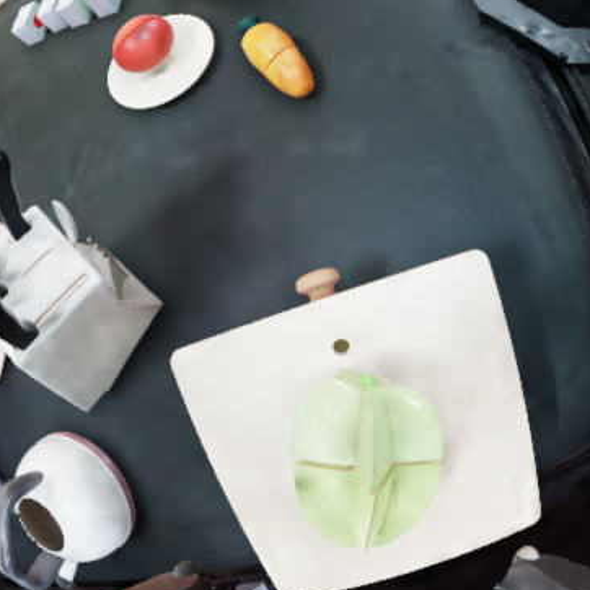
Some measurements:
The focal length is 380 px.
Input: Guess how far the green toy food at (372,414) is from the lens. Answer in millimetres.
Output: 106
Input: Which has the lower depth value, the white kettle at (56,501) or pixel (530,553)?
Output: pixel (530,553)
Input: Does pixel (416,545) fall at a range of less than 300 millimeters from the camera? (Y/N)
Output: Y.
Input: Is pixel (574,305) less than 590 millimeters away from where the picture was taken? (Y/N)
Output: Y.
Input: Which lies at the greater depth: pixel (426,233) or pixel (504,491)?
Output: pixel (426,233)
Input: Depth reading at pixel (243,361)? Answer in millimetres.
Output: 159
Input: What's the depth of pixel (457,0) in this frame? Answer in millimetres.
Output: 249
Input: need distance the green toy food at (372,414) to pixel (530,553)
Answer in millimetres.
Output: 61
